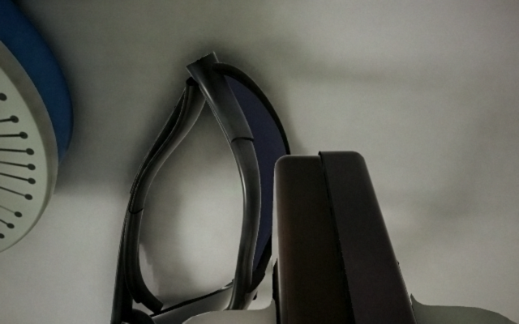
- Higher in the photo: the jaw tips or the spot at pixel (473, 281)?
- the jaw tips
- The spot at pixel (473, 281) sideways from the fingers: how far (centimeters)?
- 8.7 centimeters right
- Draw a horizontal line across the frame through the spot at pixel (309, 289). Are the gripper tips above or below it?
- above
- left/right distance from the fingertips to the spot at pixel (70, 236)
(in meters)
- 0.088 meters left
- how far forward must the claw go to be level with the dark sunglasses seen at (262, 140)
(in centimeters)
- 6.8 centimeters
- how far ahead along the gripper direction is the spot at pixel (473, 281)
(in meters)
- 0.087 meters
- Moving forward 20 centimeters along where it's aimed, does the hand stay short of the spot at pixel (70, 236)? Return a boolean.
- false
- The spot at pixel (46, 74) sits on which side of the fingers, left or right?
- left
